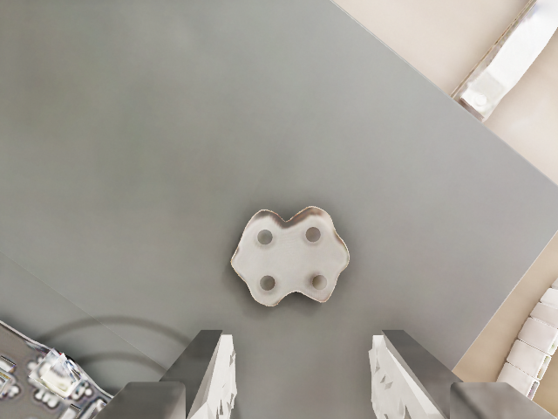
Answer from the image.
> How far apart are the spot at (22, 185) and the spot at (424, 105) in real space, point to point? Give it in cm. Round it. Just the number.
10
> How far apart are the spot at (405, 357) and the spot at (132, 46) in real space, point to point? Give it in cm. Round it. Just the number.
9
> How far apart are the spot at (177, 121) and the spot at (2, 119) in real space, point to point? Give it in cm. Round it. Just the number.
4
